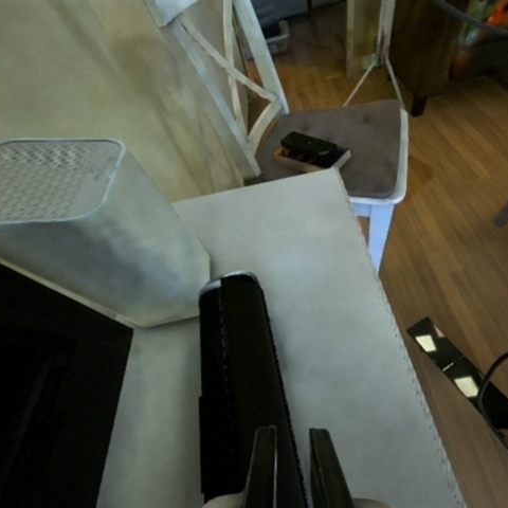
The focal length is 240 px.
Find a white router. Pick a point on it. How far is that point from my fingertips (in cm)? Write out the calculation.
Where the fingertips would meet: at (292, 456), depth ≈ 8.8 cm
White router: at (131, 237), depth ≈ 19.5 cm
Forward = object depth − fingertip depth = 19.5 − 8.8 = 10.7 cm
Right of the fingertips ≈ -12.4 cm
Down from the fingertips ≈ -8.7 cm
Total distance = √(forward² + right² + down²) = √(10.7² + (-12.4)² + (-8.7)²) = 18.5 cm
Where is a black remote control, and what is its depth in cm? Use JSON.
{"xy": [295, 139], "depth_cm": 67.0}
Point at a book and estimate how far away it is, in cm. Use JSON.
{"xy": [296, 163], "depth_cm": 66.9}
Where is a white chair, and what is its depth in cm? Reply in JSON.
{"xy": [228, 127], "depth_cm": 58.6}
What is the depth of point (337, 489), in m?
0.062
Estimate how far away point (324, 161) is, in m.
0.616
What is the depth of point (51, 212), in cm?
16.5
